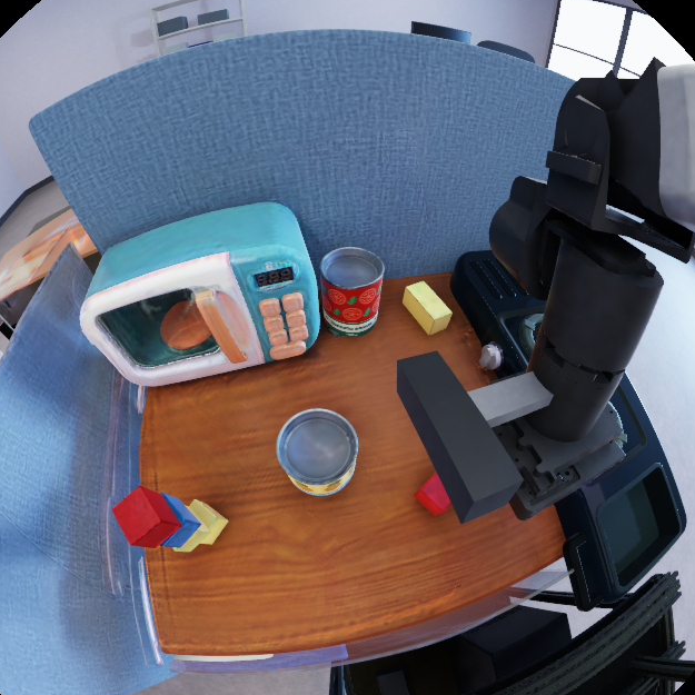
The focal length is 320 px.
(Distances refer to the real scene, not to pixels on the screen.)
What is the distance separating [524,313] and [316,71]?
344 mm

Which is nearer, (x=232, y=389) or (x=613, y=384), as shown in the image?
(x=613, y=384)

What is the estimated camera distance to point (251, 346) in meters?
0.32

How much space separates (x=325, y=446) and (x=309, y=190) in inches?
9.86

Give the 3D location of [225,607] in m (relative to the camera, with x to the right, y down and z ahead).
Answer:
(-0.107, 0.230, 0.207)

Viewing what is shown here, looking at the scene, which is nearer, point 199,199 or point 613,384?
point 613,384

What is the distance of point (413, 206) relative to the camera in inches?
13.93

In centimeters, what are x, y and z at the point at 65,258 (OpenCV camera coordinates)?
(-41.4, -14.0, 33.7)

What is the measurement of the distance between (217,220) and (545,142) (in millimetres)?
393

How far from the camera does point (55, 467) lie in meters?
0.27

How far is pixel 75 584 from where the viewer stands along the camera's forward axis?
0.21 meters

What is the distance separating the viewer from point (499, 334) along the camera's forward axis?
33.9 centimetres

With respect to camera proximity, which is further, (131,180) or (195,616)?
(131,180)

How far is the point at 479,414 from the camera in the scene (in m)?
0.14

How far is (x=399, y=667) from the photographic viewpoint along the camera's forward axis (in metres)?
0.47

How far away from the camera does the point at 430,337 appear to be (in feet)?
1.26

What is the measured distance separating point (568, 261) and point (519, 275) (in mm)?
54
